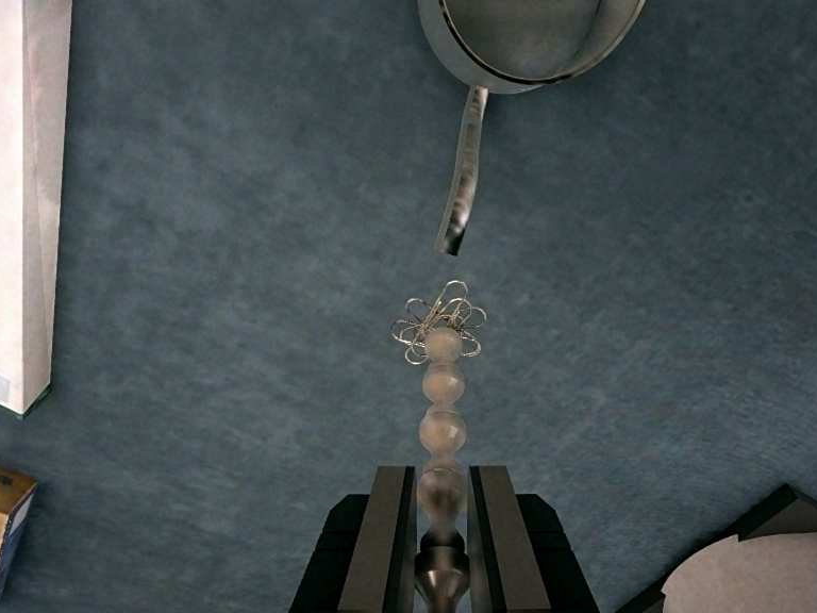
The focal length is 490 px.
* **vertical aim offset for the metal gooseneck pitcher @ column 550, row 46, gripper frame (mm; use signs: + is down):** -131
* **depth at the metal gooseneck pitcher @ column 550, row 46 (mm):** 216
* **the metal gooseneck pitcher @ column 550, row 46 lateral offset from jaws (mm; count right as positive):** +48
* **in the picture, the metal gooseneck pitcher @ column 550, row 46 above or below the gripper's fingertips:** above
